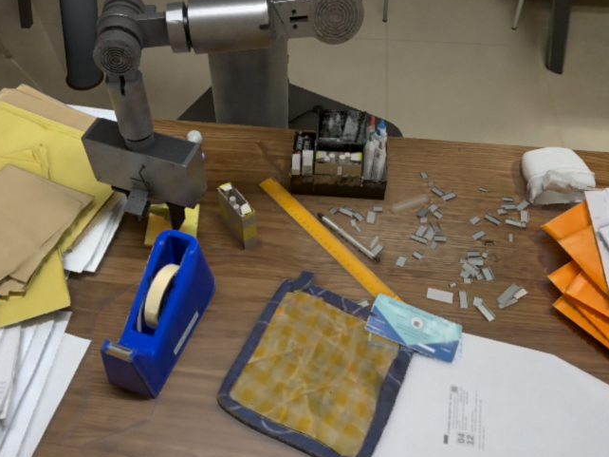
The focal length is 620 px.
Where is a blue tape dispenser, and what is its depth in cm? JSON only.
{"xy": [138, 371], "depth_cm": 73.5}
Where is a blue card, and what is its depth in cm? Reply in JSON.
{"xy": [441, 339], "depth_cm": 82.6}
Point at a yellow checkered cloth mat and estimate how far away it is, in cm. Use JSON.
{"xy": [288, 360], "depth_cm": 80.5}
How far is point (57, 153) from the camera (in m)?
0.99
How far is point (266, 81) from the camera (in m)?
1.19
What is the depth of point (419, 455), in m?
0.74
